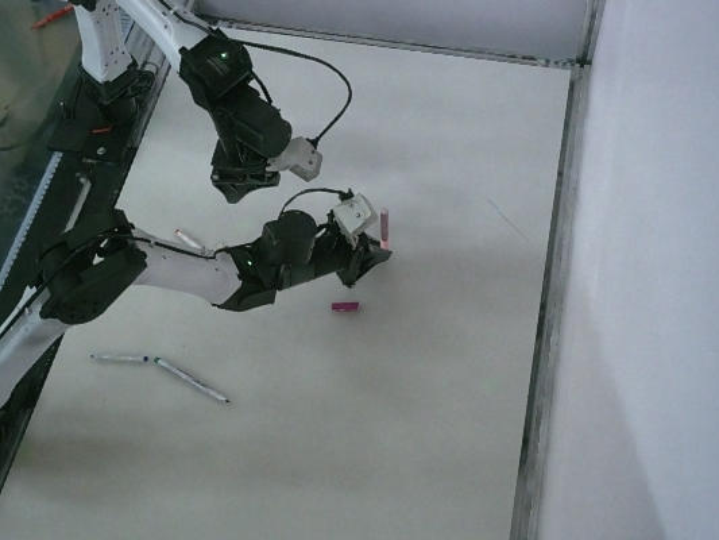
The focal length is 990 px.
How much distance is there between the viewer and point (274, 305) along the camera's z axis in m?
1.522

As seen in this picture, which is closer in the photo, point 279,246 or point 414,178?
point 279,246

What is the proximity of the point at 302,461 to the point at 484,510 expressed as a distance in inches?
10.24

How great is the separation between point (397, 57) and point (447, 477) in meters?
0.782

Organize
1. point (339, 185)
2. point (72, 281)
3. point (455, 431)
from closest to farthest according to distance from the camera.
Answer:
point (72, 281) < point (455, 431) < point (339, 185)

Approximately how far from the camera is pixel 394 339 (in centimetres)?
148.3

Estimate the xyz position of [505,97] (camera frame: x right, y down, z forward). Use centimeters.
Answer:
(25.2, -29.7, 171.6)

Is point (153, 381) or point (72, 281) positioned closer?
point (72, 281)

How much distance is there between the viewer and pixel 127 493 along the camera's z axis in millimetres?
1377

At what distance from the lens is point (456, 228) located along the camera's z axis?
158.0 cm

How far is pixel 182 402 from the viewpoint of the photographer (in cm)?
144.4

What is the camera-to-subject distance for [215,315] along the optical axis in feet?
4.980

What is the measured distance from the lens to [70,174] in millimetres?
1662

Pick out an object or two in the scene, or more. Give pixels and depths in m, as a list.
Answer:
- white pen [220, 396]: 1.438 m

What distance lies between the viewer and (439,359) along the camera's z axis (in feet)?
4.797

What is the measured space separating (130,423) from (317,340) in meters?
0.297

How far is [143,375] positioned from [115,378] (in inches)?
1.66

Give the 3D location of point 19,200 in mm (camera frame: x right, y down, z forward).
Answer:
(-564, -115, 1644)
